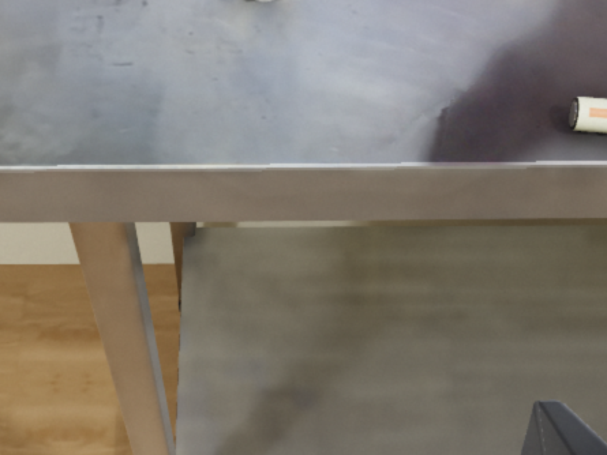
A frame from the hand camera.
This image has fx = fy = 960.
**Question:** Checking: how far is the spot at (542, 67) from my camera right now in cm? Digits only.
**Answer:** 43.7

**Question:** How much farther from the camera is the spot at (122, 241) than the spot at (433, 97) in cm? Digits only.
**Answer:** 11.2

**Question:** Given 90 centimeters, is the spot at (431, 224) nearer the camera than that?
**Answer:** no

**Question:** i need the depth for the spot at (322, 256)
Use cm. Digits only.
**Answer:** 122.1

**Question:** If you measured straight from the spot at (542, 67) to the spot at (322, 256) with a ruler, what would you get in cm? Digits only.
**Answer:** 79.6

